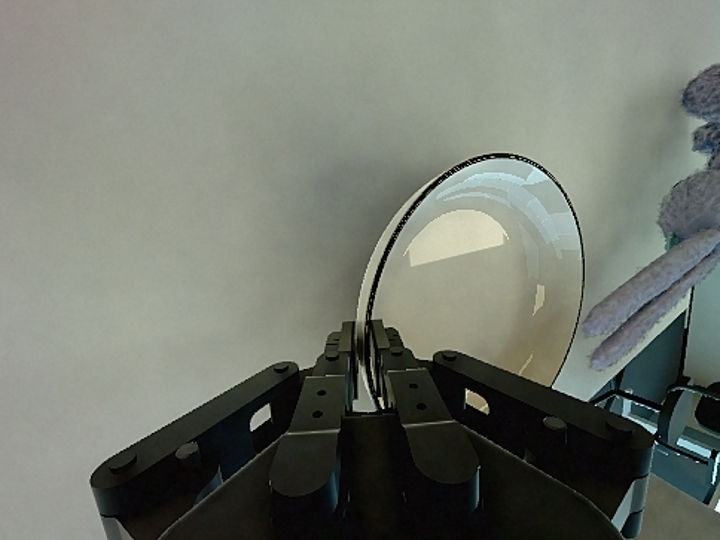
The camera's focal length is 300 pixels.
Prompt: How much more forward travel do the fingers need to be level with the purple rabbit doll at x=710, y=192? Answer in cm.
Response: 17 centimetres

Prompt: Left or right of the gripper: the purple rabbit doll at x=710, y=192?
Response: right

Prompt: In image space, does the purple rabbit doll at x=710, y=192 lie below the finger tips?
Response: no

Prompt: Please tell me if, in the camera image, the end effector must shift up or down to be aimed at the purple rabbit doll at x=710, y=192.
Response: up

